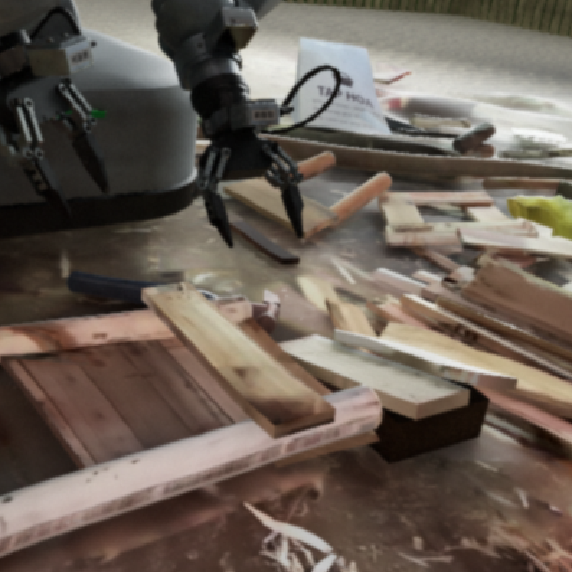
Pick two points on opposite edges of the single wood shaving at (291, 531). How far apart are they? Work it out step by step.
Actual size ≈ 7.6 cm
Opposite edges: (250, 512), (332, 550)
Size in pixels = √((332 − 250)² + (550 − 512)²) = 90 px
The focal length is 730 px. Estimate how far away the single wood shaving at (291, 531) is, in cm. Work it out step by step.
Depth = focal length × actual size ÷ size in pixels = 730 × 7.6 ÷ 90 = 61.6 cm
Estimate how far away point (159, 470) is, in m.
0.572
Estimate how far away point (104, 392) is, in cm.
70.4
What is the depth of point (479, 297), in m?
1.032
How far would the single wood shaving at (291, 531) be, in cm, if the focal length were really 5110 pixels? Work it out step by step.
Depth = focal length × actual size ÷ size in pixels = 5110 × 7.6 ÷ 90 = 431.5 cm
